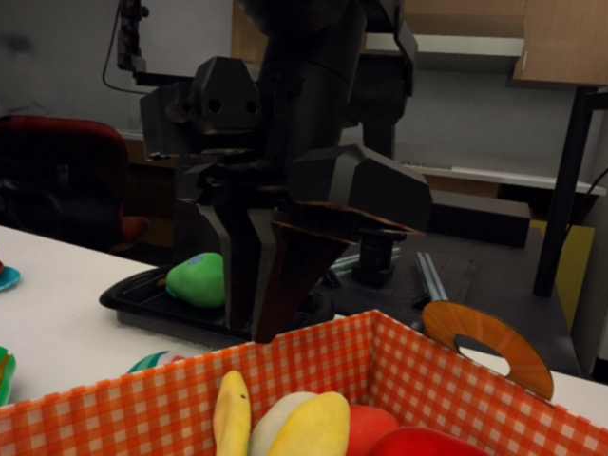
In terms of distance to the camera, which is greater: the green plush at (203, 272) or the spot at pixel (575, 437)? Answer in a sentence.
That's the green plush at (203, 272).
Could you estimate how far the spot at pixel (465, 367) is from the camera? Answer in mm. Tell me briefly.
Roughly 254 mm from the viewpoint.
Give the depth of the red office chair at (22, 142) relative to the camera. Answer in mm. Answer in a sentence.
The camera is 1705 mm from the red office chair at (22, 142).
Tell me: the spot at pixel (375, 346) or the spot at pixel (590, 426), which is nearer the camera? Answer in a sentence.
The spot at pixel (590, 426) is in front.
